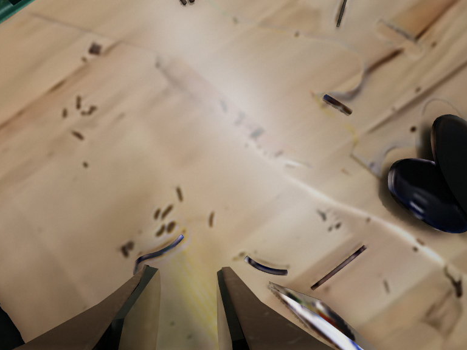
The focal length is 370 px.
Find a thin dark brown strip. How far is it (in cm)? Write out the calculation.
Location: (356, 253)
Endpoints: (311, 289), (365, 246)
Apparent span = sqrt((365 - 311)^2 + (289 - 246)^2) = 69 px
Physical span: about 3.5 cm
Depth = focal length * physical span / apparent span = 370 * 3.5 / 69 = 18.8 cm
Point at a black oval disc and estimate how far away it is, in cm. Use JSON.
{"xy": [452, 140], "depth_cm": 17.9}
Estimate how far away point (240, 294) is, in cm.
9.0
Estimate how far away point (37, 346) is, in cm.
6.2
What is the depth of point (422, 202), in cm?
18.1
